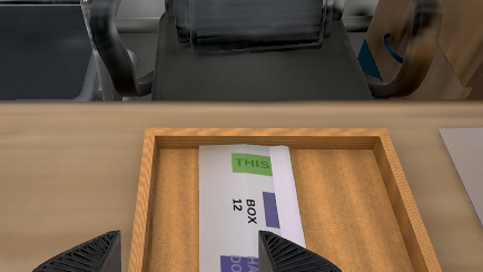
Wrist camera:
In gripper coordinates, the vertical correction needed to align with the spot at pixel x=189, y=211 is 0.7 in down.
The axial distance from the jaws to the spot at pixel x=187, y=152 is 5.6 in.
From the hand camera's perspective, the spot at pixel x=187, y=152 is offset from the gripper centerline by 0.6 in up.
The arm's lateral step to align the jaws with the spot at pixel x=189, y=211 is 0.3 in to the left.
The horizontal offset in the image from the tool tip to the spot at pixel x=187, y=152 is 0.4 in to the left.
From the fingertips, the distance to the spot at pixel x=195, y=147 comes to 5.7 in.
